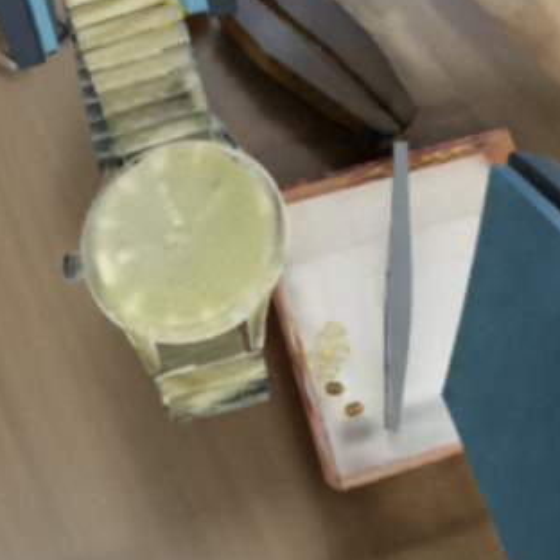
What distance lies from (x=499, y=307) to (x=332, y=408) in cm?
15.1

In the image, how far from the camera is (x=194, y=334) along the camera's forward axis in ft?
0.373

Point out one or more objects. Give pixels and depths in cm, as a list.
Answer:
- grey tweezers [392, 341]: 20.7 cm
- gold stretch band watch [214, 268]: 11.4 cm

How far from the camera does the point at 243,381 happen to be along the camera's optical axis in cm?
11.8

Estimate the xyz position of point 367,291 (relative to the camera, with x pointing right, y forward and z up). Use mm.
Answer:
(27, 220, -4)

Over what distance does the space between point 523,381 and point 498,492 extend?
0.45 inches

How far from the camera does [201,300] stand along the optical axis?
0.113 metres

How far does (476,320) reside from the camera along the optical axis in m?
0.072

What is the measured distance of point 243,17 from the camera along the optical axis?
0.717ft

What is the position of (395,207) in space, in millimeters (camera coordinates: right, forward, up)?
(34, 206, 21)

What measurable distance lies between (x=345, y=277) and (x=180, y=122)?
0.114 m

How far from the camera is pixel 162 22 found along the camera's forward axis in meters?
0.107

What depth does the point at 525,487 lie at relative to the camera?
0.057 m

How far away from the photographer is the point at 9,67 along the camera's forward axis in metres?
0.220

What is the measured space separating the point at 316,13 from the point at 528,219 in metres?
0.179
